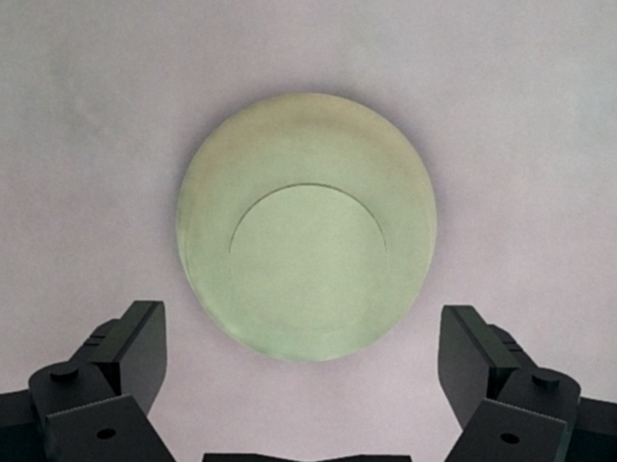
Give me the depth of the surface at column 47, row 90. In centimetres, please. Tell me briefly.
Roughly 24.3 cm.
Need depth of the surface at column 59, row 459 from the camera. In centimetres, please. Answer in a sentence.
The surface at column 59, row 459 sits about 7.7 cm away.
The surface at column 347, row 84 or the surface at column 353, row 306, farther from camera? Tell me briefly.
The surface at column 347, row 84, by depth.
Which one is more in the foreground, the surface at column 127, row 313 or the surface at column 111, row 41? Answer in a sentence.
The surface at column 127, row 313 is closer.
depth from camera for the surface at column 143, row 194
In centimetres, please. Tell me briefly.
Somewhere near 25.4 cm.
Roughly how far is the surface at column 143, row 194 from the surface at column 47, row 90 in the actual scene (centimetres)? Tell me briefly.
About 5.9 cm apart.
